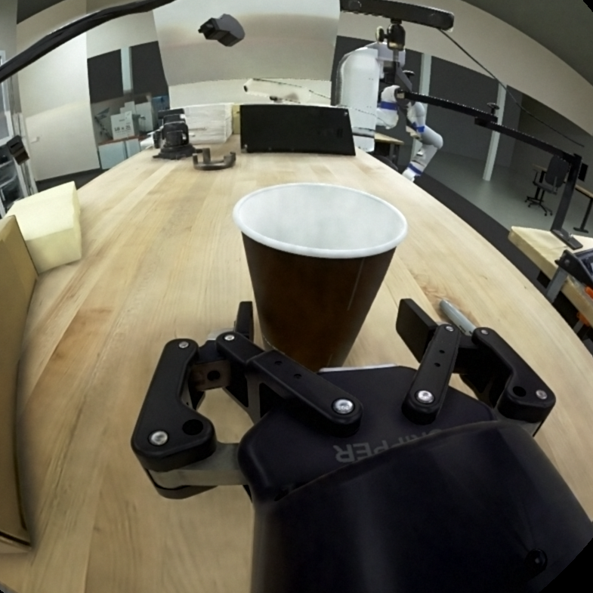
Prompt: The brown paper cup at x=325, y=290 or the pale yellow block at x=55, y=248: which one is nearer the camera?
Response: The brown paper cup

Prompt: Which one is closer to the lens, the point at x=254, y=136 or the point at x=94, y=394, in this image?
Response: The point at x=94, y=394

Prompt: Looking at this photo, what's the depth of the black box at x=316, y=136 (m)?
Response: About 0.719 m

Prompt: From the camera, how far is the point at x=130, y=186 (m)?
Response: About 0.503 m

